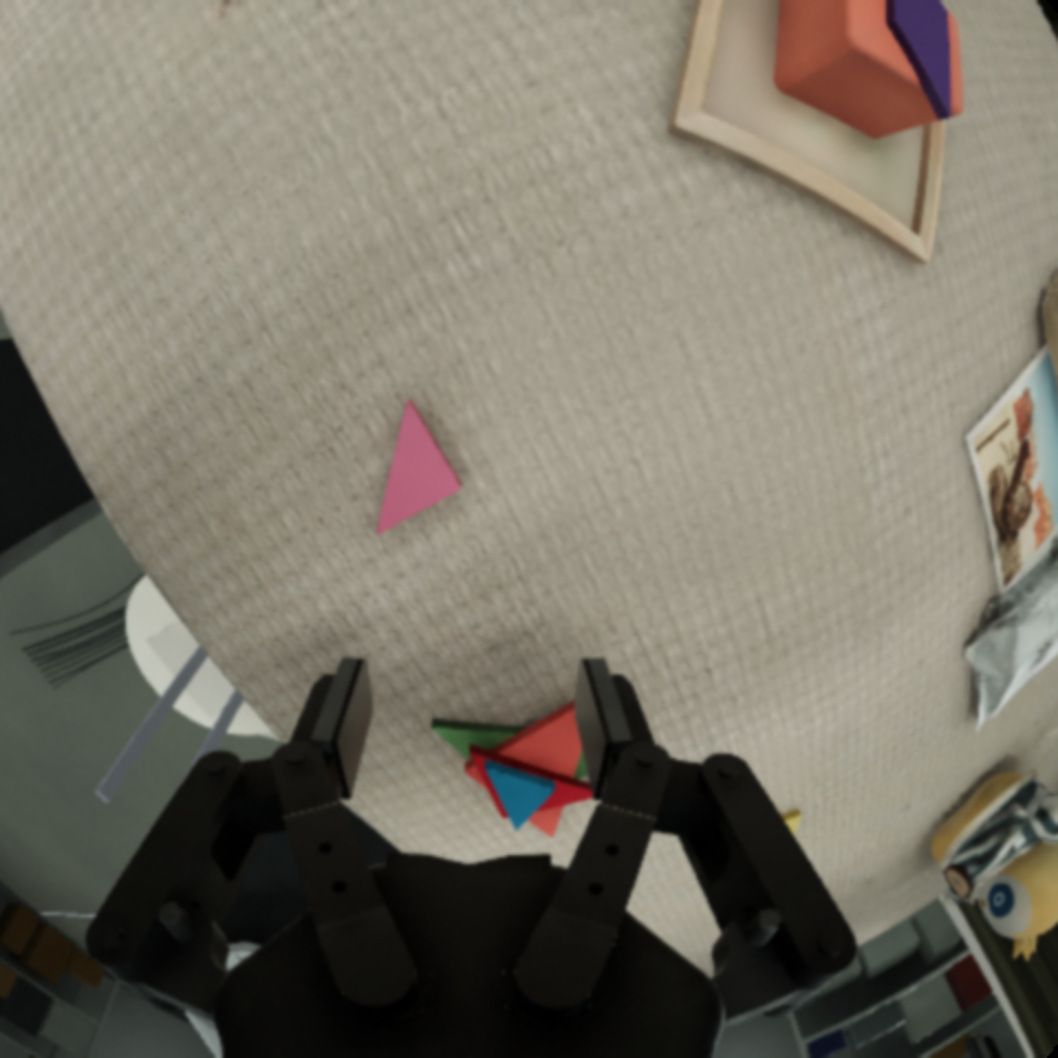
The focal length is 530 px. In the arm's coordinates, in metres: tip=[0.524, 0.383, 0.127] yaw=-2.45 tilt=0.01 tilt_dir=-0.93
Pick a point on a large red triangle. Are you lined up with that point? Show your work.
Large red triangle: pixel (558, 739)
Spot straight below the gripper: (474, 594)
Gap right in the image ≈ 0.036 m
Gap up in the image ≈ -0.066 m
Image right, in the arm's axes = (cos(yaw), sin(yaw)) = (cos(-2.45), sin(-2.45)) = (-0.770, -0.638)
Image up, in the arm's axes = (-sin(yaw), cos(yaw)) = (0.638, -0.770)
Move = gap right * image right + gap up * image up = 0.036 * (-0.770, -0.638) + (-0.066) * (0.638, -0.770) = (-0.070, 0.028) m
New position = tip + move = (0.524, 0.383) + (-0.070, 0.028) = (0.454, 0.411) m
Distance to move = sqrt((-0.070)^2 + 0.028^2) = 0.075 m
Lined up (within 0.02 m)? 0.075 >= 0.02, so no
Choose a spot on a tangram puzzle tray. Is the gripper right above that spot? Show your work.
Tangram puzzle tray: pixel (717, 69)
Spot straight below the gripper: (474, 594)
Gap right in the image ≈ 0.086 m
Gap up in the image ≈ 0.206 m
Image right, in the arm's axes = (cos(yaw), sin(yaw)) = (cos(-2.45), sin(-2.45)) = (-0.770, -0.638)
Image up, in the arm's axes = (-sin(yaw), cos(yaw)) = (0.638, -0.770)
Move = gap right * image right + gap up * image up = 0.086 * (-0.770, -0.638) + 0.206 * (0.638, -0.770) = (0.065, -0.213) m
New position = tip + move = (0.524, 0.383) + (0.065, -0.213) = (0.589, 0.170) m
Distance to move = sqrt(0.065^2 + (-0.213)^2) = 0.223 m
Lined up (within 0.02 m)? 0.223 >= 0.02, so no
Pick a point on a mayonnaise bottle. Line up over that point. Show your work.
Mayonnaise bottle: pixel (1056, 355)
Spot straight below the gripper: (474, 594)
Gap right in the image ≈ 0.293 m
Gap up in the image ≈ 0.128 m
Image right, in the arm's axes = (cos(yaw), sin(yaw)) = (cos(-2.45), sin(-2.45)) = (-0.770, -0.638)
Image up, in the arm's axes = (-sin(yaw), cos(yaw)) = (0.638, -0.770)
Move = gap right * image right + gap up * image up = 0.293 * (-0.770, -0.638) + 0.128 * (0.638, -0.770) = (-0.144, -0.285) m
New position = tip + move = (0.524, 0.383) + (-0.144, -0.285) = (0.380, 0.098) m
Distance to move = sqrt((-0.144)^2 + (-0.285)^2) = 0.319 m
Already lined up (within 0.02 m)? 0.319 >= 0.02, so no
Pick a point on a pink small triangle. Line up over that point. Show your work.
Pink small triangle: pixel (424, 466)
Spot straight below the gripper: (474, 594)
Gap right in the image ≈ -0.017 m
Gap up in the image ≈ 0.053 m
Image right, in the arm's axes = (cos(yaw), sin(yaw)) = (cos(-2.45), sin(-2.45)) = (-0.770, -0.638)
Image up, in the arm's axes = (-sin(yaw), cos(yaw)) = (0.638, -0.770)
Move = gap right * image right + gap up * image up = -0.017 * (-0.770, -0.638) + 0.053 * (0.638, -0.770) = (0.047, -0.030) m
New position = tip + move = (0.524, 0.383) + (0.047, -0.030) = (0.571, 0.353) m
Distance to move = sqrt(0.047^2 + (-0.030)^2) = 0.056 m
Already lined up (within 0.02 m)? 0.056 >= 0.02, so no
